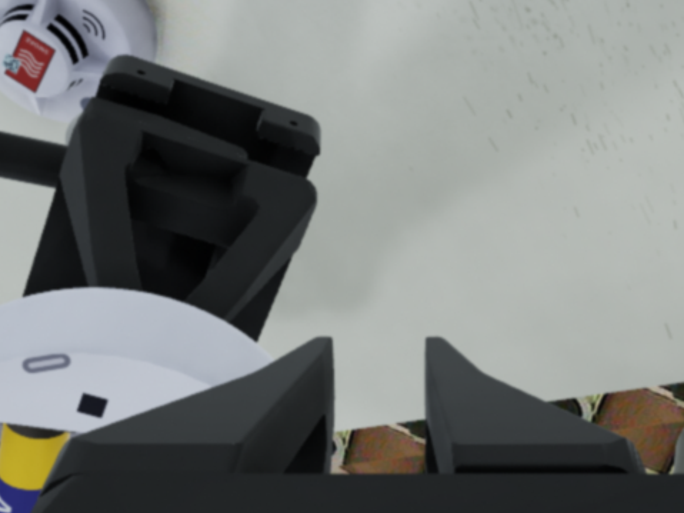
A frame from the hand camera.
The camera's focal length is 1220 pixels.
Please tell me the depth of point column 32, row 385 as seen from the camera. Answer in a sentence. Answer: The camera is separated from point column 32, row 385 by 24.9 cm.
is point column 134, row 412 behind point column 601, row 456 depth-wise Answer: yes
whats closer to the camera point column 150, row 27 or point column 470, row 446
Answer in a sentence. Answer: Comparing how far point column 150, row 27 and point column 470, row 446 are from the camera, the nearer is point column 470, row 446.
